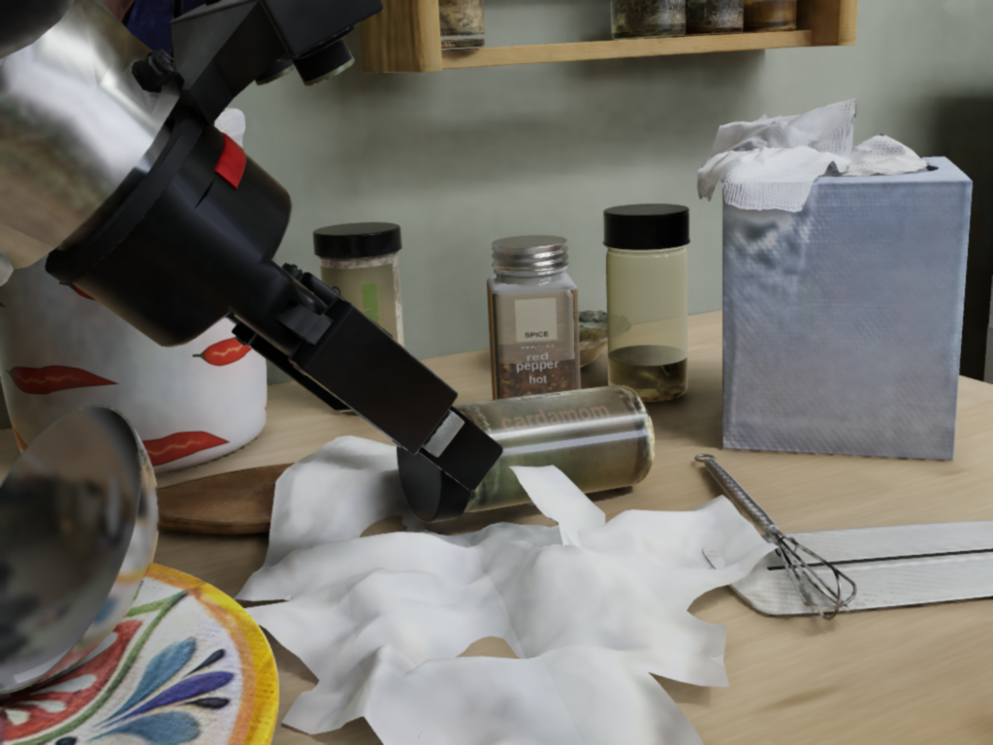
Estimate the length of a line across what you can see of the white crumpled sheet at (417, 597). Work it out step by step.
Actual span ≈ 17.6 cm
Endpoints: (252, 573), (725, 642)
Span in the image = sqrt((725 - 252)^2 + (642 - 573)^2) = 478 px
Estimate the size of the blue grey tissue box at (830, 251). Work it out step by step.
Actual span ≈ 18.1 cm
Endpoints: (820, 453), (839, 101)
Span in the image = sqrt((839 - 820)^2 + (453 - 101)^2) = 353 px
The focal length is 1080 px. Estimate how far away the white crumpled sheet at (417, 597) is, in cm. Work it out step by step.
Depth = focal length * actual span / span in the image = 1080 * 17.6 / 478 = 39.8 cm
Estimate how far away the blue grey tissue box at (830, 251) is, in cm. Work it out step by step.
Depth = focal length * actual span / span in the image = 1080 * 18.1 / 353 = 55.4 cm
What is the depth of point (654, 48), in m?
0.699
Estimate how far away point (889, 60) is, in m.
0.873
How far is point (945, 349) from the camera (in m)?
0.503
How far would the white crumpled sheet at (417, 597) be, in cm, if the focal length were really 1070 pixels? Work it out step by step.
Depth = focal length * actual span / span in the image = 1070 * 17.6 / 478 = 39.4 cm
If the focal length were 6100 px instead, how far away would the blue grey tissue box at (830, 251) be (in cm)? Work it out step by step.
Depth = focal length * actual span / span in the image = 6100 * 18.1 / 353 = 312.8 cm
